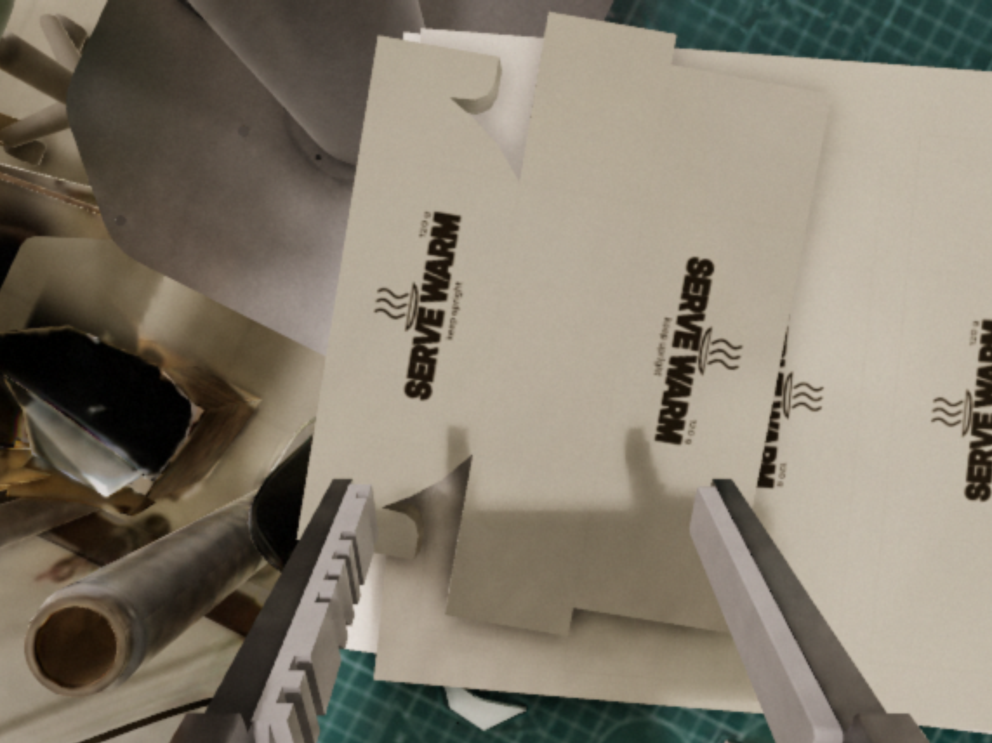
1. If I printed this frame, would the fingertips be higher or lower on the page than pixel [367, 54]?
lower
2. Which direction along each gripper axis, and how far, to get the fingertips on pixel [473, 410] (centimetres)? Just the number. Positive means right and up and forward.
(-1.9, -4.3, 10.9)
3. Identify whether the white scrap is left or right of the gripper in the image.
left
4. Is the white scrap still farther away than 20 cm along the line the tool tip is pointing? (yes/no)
no
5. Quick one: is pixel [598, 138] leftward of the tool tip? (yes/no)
no
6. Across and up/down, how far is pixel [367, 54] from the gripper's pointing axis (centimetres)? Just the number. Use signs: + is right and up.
(-11.3, 9.6)
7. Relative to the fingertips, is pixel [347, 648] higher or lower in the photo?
lower
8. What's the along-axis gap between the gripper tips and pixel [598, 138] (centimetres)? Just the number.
15.3
